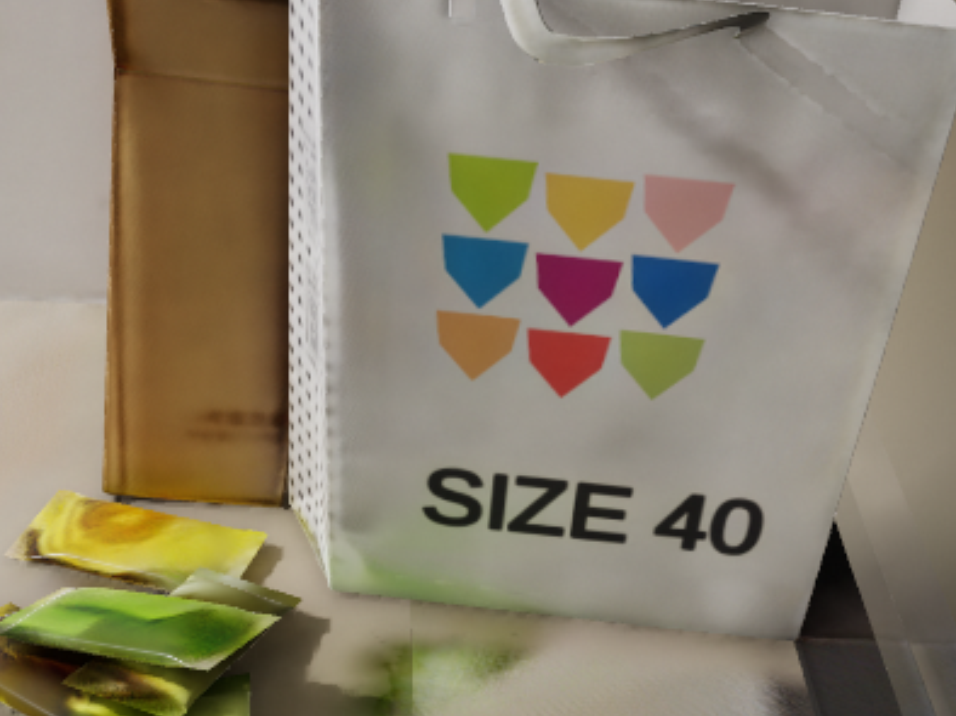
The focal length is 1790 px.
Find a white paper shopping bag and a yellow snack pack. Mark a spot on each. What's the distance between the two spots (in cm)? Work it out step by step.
White paper shopping bag: pixel (651, 256), depth ≈ 89.7 cm
Yellow snack pack: pixel (217, 547), depth ≈ 106.0 cm
Difference across the image ≈ 28.9 cm
Depth difference = 106.0 − 89.7 = 16.3 cm
Distance = √(difference across the image² + depth difference²) = √(28.9² + 16.3²) = 33.2 cm
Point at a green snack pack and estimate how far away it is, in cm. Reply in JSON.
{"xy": [127, 629], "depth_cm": 92.0}
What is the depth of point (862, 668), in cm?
103.8
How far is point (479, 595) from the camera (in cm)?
105.0
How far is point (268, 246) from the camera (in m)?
1.02
